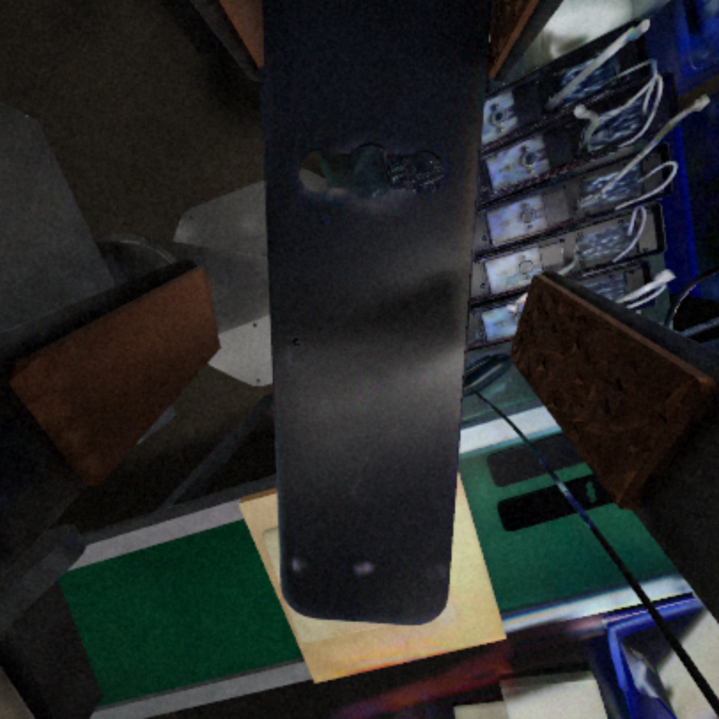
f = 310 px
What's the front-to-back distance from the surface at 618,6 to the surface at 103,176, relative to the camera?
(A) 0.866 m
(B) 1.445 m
A
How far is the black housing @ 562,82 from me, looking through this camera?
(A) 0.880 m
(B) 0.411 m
B
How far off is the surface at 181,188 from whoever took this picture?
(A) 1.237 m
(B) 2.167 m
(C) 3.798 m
A
